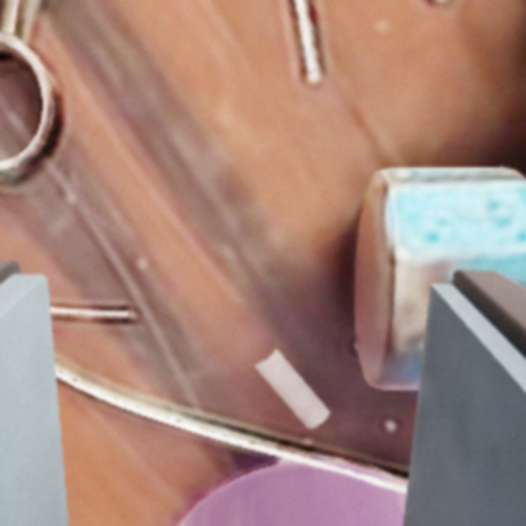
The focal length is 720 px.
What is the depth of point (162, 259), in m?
0.15
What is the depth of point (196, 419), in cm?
16.5
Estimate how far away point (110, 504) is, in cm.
17.4
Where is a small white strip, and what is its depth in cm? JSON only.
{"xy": [285, 385], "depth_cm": 15.9}
